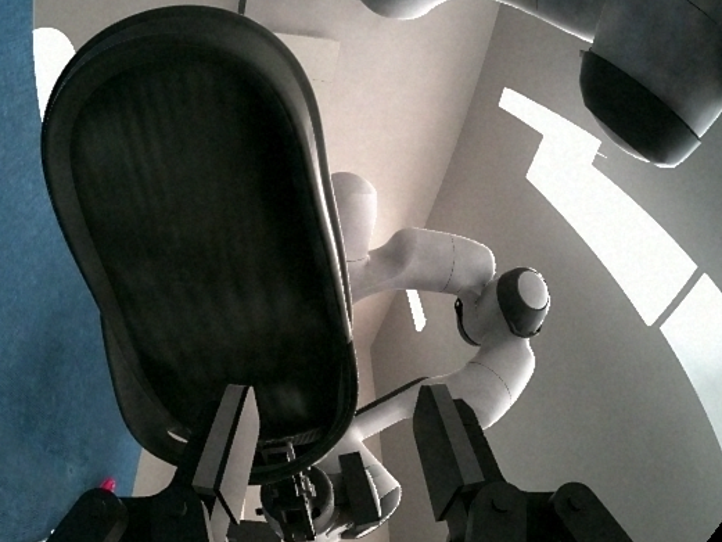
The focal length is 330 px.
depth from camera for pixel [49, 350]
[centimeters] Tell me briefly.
Measured from the camera, pixel [49, 350] is 23.3 centimeters away.
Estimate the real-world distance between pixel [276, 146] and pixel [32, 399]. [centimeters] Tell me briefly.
The estimated distance from pixel [32, 399] to pixel [276, 146] is 36.9 centimeters.
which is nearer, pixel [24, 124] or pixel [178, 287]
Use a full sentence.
Looking at pixel [24, 124] and pixel [178, 287], the camera sits closer to pixel [178, 287].
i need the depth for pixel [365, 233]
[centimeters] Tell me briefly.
Pixel [365, 233] sits 51.4 centimeters from the camera.
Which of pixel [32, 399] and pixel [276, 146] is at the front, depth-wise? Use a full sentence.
Comparing how far pixel [32, 399] and pixel [276, 146] are from the camera, the nearer is pixel [276, 146].
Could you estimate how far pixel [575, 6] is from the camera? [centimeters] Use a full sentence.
From the look of it, pixel [575, 6] is 16.8 centimeters from the camera.
